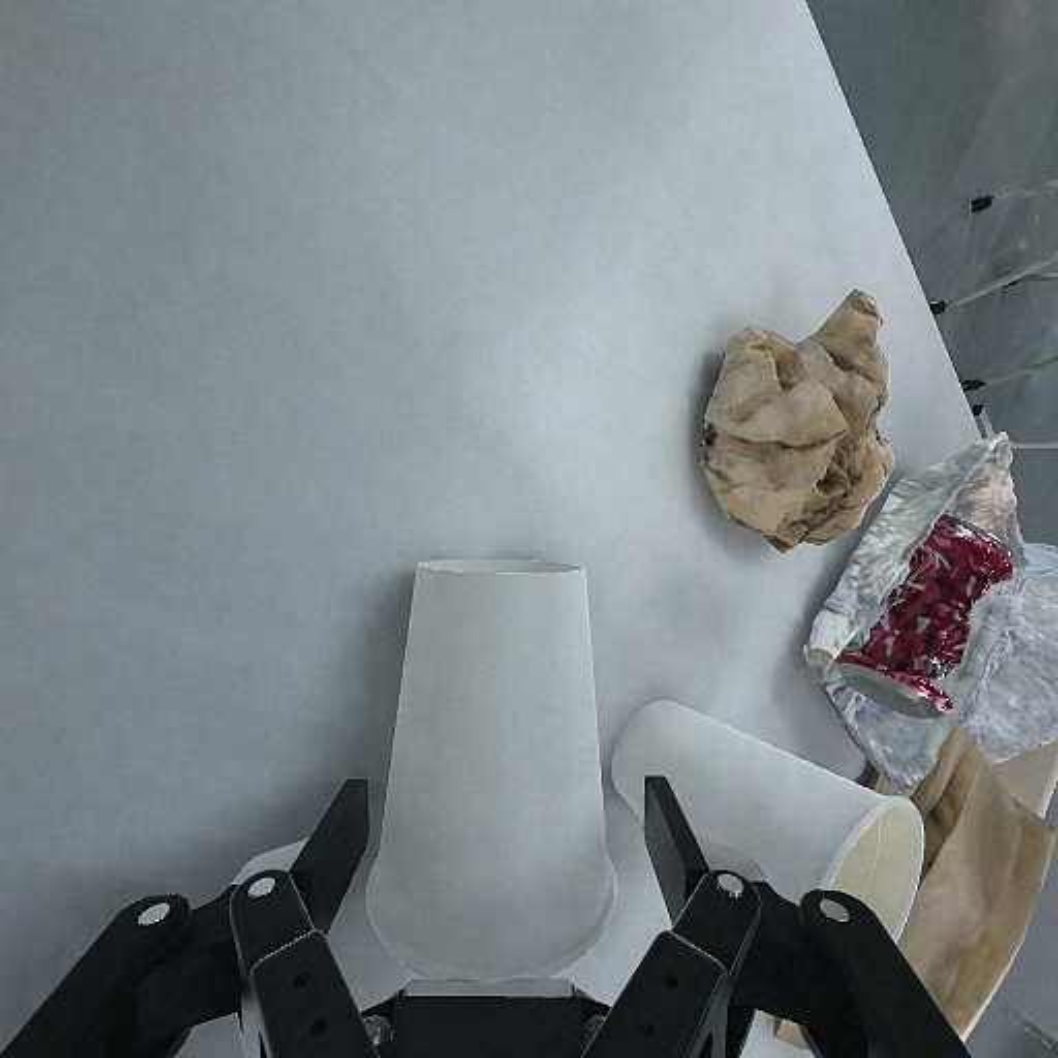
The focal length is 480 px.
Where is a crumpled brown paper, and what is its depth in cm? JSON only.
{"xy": [790, 455], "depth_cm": 20.5}
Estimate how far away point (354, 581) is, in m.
0.161
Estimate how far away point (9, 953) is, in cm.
12.9
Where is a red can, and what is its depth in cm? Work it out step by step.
Pixel: (889, 674)
Edge pixels: (878, 704), (999, 539)
Span in pixels = sqrt((999 - 878)^2 + (704 - 539)^2) = 205 px
Real span: about 12.6 cm
Depth = focal length * real span / span in pixels = 480 * 12.6 / 205 = 29.5 cm
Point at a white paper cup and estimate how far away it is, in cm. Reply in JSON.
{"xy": [513, 860], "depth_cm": 12.3}
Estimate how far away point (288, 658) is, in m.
0.154
